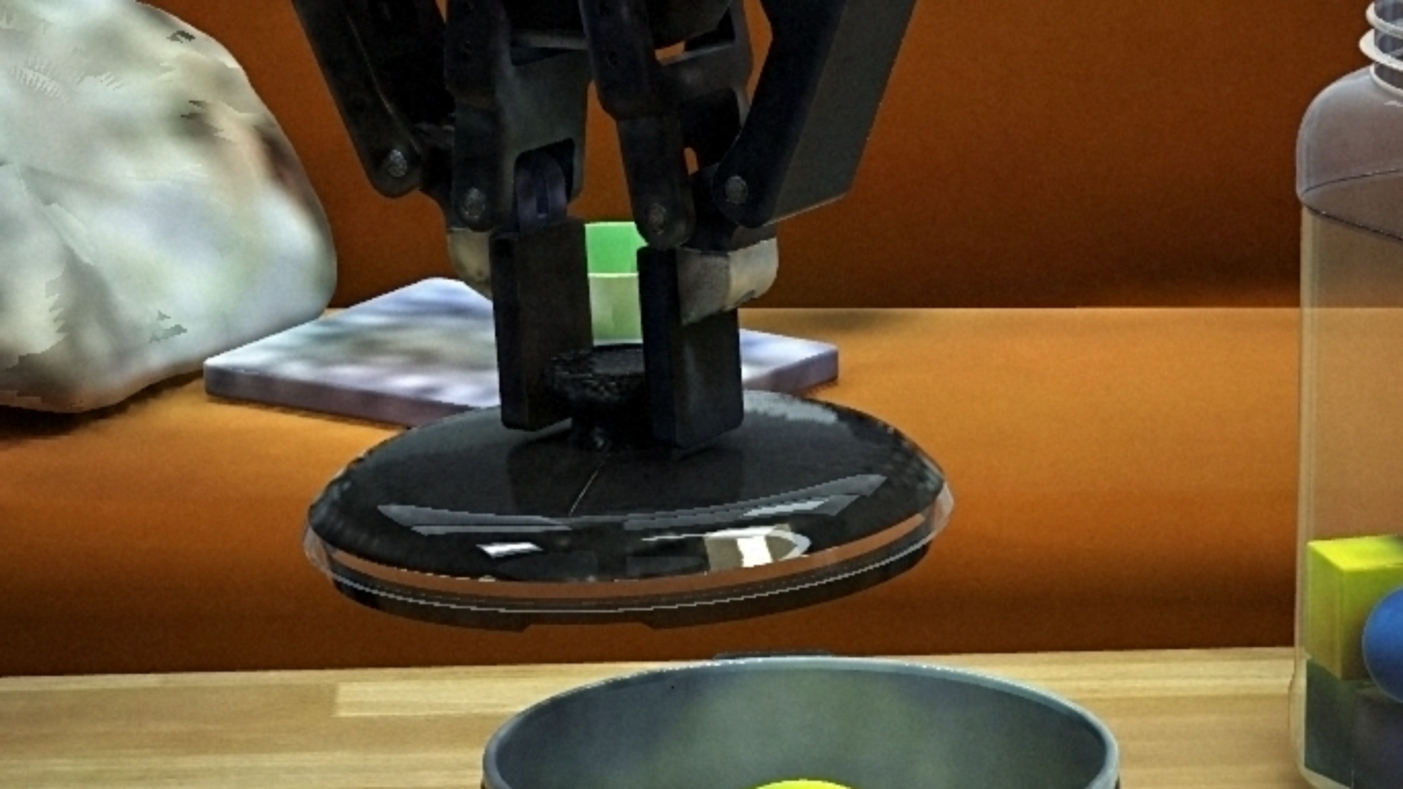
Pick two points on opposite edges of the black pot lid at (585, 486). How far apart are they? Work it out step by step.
Real span ~ 11.7 cm
Edge pixels: (318, 494), (946, 477)
Apparent span = sqrt((946 - 318)**2 + (494 - 477)**2) = 628 px
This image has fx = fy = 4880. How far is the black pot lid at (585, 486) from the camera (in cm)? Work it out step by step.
Depth = focal length * real span / apparent span = 4880 * 11.7 / 628 = 90.9 cm
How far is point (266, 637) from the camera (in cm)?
270.8
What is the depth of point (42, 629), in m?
2.712
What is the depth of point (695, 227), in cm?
88.9
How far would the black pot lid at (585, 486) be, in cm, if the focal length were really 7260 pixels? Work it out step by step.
Depth = focal length * real span / apparent span = 7260 * 11.7 / 628 = 135.3 cm
